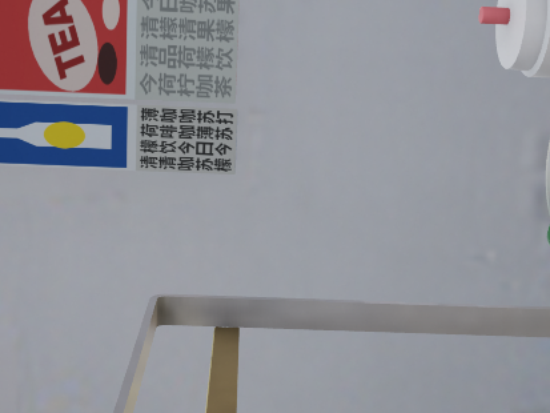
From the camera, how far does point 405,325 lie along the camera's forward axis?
386 mm

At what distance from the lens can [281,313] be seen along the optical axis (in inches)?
15.10

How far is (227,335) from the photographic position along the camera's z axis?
14.80 inches

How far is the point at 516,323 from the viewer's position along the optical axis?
1.270 feet

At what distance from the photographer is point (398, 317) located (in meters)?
0.385

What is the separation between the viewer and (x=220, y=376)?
0.337 meters

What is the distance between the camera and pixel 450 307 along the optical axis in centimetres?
38.5

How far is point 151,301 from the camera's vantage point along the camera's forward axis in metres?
0.373

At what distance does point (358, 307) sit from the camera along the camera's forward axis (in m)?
0.384
